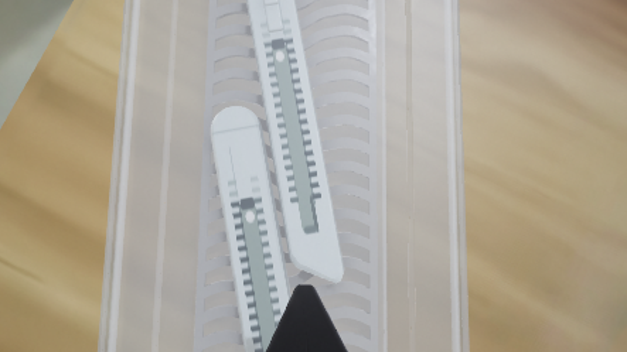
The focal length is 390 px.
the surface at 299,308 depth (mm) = 87
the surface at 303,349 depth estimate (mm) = 71
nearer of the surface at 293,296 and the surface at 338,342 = surface at 338,342
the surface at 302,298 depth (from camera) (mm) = 92
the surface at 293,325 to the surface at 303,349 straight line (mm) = 9
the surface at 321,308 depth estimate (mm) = 88
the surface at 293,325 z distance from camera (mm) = 79
